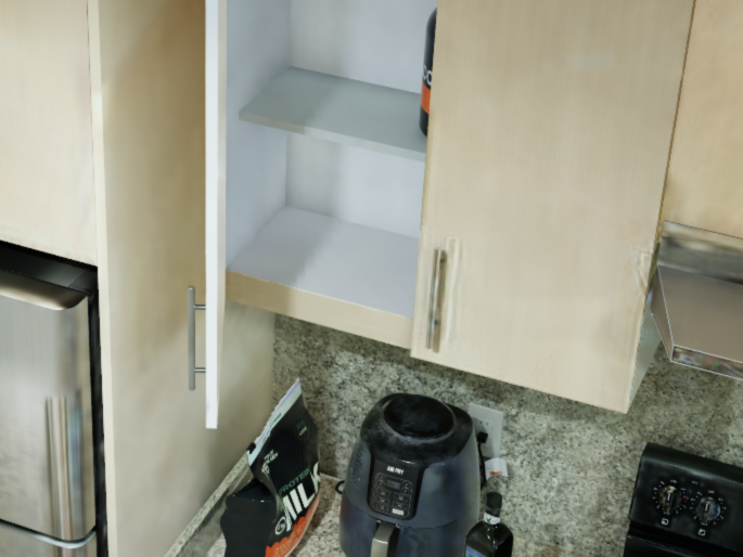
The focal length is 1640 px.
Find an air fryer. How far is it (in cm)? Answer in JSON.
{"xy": [413, 463], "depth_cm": 317.0}
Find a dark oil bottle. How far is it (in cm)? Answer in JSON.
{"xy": [489, 541], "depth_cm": 311.2}
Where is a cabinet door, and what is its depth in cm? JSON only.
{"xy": [216, 55], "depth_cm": 243.6}
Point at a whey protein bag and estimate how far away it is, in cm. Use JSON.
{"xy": [284, 503], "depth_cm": 331.8}
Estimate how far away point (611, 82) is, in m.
2.588
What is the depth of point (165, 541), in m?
3.207
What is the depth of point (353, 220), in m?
3.274
